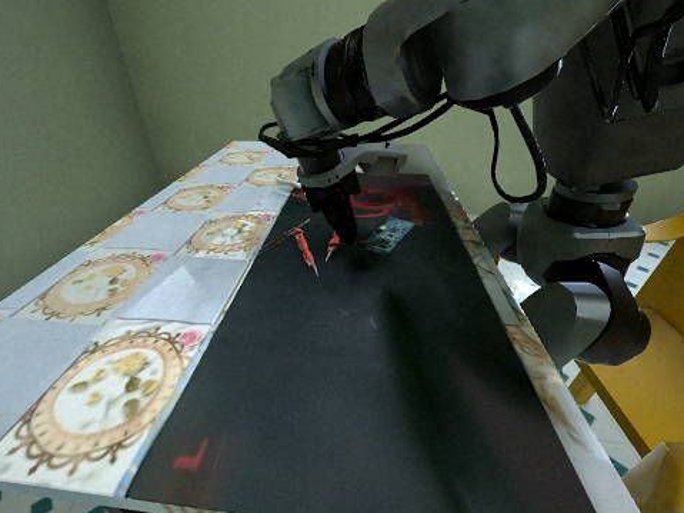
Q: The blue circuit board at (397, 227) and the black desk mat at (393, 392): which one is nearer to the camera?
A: The black desk mat.
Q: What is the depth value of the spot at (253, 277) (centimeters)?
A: 40.5 centimeters.
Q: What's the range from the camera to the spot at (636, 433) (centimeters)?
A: 54.2 centimeters.
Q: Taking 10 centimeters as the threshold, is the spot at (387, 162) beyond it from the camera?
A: Yes.
